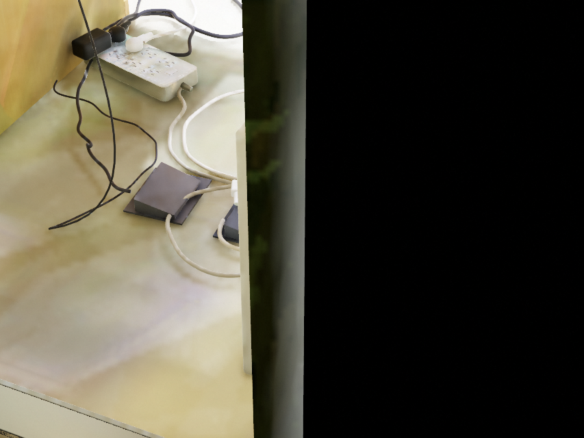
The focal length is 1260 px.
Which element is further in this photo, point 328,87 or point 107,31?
point 107,31

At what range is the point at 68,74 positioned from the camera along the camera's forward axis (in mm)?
2304

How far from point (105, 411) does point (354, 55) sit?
2.573 ft

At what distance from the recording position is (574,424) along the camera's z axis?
118.5cm

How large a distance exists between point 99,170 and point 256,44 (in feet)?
3.79

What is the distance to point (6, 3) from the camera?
6.784ft

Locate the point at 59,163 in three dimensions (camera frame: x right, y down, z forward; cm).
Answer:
(-38.6, -9.2, 208.8)

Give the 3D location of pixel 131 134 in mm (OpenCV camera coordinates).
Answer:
(-275, -145, 2155)

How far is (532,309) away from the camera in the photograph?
112.4cm

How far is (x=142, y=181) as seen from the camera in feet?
6.72

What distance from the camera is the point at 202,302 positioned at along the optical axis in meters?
1.82

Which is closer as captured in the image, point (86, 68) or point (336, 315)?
point (336, 315)

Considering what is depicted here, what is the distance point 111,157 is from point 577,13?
1273 millimetres

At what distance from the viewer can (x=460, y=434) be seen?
1.26m

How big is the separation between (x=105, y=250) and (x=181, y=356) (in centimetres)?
26.4

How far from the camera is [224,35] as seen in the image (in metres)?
2.38
